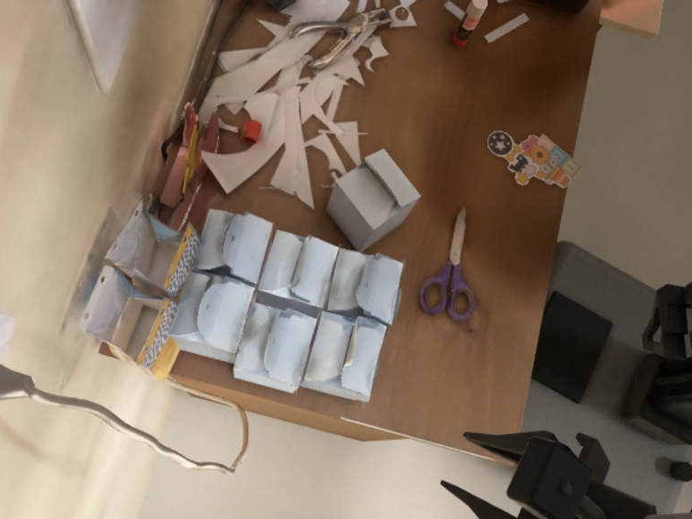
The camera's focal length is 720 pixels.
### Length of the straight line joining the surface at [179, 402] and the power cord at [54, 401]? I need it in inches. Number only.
47.4

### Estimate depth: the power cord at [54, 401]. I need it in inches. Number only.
17.3

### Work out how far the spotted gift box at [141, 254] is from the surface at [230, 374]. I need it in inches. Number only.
6.0

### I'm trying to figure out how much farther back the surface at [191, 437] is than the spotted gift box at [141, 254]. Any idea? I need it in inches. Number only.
34.6

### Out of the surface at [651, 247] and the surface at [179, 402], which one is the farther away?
surface at [651, 247]

